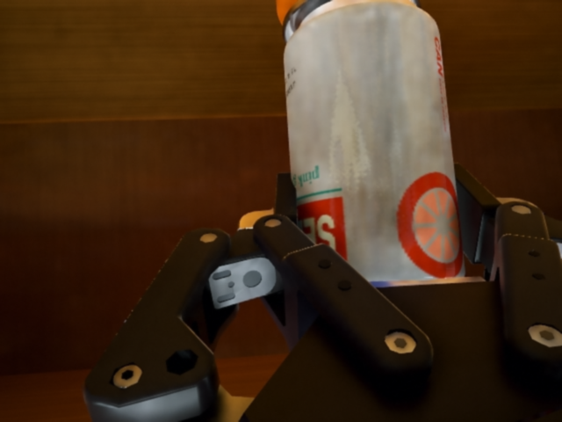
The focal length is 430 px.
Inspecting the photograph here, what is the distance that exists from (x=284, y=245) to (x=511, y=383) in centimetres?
5.8

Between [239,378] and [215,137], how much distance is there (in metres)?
0.285

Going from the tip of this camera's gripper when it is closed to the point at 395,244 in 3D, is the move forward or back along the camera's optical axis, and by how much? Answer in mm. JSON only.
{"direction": "back", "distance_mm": 47}

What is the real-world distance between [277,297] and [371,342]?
5.5 centimetres

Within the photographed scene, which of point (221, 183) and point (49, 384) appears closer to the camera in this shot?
point (49, 384)

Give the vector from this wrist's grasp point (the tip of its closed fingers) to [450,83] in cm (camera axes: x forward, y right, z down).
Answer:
(30.4, 15.5, -13.3)

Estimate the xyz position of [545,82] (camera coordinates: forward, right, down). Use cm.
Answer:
(49.0, 30.4, -14.8)

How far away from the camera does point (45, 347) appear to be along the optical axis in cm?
47.8

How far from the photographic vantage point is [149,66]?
0.399 meters

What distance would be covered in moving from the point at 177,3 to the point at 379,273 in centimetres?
27.3

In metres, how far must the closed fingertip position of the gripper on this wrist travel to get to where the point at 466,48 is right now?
0.307

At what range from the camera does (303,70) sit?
0.144m

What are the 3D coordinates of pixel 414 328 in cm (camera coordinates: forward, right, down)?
(7.7, 2.4, 2.1)

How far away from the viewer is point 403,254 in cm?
12.5

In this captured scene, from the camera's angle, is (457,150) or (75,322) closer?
(75,322)

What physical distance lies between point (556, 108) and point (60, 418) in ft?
2.172

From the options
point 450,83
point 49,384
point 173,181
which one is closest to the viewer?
point 49,384

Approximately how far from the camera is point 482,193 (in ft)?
0.451

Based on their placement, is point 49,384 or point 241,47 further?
point 49,384

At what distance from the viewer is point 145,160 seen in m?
0.520

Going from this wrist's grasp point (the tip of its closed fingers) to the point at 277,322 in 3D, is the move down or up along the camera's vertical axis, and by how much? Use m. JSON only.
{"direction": "down", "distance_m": 0.041}

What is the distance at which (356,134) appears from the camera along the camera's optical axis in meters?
0.131

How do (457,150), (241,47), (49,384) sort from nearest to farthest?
1. (241,47)
2. (49,384)
3. (457,150)

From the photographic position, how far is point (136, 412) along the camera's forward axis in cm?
7.4

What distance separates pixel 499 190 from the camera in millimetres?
553

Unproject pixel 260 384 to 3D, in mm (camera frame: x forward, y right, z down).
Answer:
(366, -18, 149)
